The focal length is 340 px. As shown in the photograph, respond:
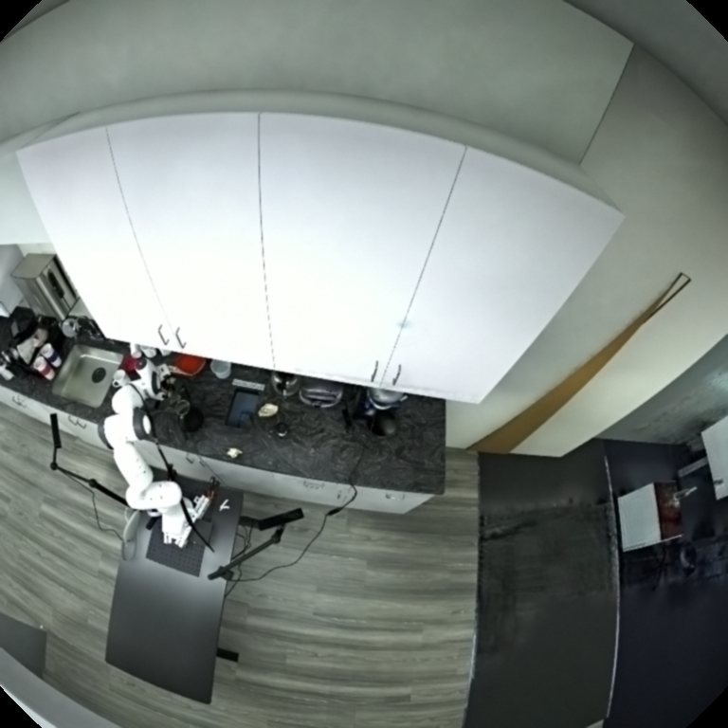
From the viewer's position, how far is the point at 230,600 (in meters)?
1.76

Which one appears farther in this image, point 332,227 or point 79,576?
point 79,576

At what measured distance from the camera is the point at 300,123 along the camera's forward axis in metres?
0.55

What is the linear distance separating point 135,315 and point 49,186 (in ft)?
2.05

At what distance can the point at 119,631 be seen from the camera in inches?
38.51

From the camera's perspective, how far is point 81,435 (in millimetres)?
1944

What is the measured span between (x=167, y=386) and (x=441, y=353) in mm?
1354

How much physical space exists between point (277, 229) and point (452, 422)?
188.8 cm

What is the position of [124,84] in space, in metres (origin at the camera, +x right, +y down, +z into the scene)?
(-0.792, -0.924, 0.623)

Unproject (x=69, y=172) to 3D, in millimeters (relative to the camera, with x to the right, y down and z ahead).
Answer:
(-849, -551, 585)

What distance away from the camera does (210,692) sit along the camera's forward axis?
92.3cm

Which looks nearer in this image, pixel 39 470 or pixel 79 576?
pixel 79 576

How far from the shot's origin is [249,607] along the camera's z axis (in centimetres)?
176.4

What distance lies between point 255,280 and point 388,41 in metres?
0.79

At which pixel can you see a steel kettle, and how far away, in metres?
(292, 387), 1.695 metres

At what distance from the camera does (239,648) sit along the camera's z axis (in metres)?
1.57

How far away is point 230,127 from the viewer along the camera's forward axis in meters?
0.55

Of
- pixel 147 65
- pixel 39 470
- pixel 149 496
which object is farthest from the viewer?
pixel 39 470
